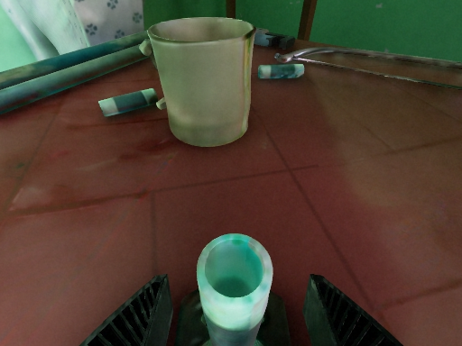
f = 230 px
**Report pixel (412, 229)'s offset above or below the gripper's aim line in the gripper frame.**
Down 2 cm

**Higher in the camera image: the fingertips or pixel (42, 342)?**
The fingertips

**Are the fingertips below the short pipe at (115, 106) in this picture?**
Yes

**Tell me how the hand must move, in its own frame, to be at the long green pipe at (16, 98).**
Left 28 cm, up 4 cm, forward 23 cm

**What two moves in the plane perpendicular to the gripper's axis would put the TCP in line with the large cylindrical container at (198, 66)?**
Left 3 cm, up 9 cm

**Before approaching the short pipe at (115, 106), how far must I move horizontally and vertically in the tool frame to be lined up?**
Left 15 cm, up 4 cm

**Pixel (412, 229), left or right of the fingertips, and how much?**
Right 13 cm

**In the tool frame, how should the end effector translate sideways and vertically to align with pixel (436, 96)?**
Right 30 cm, up 4 cm

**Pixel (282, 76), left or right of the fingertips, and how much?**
Right 8 cm

